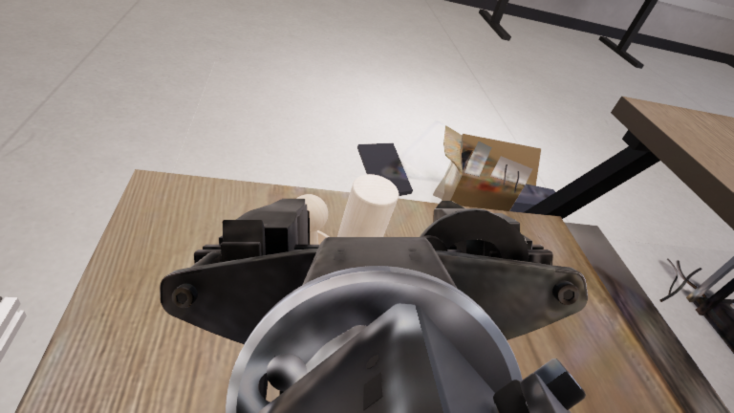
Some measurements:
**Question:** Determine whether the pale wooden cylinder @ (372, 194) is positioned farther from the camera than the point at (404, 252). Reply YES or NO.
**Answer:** YES.

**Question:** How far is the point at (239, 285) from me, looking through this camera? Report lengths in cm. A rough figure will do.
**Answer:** 10 cm.

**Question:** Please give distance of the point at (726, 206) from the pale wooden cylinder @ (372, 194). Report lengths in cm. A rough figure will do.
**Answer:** 22 cm.

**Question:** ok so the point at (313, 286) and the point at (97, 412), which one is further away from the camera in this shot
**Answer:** The point at (97, 412).

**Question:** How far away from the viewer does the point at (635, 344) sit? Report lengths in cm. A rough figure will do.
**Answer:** 33 cm.

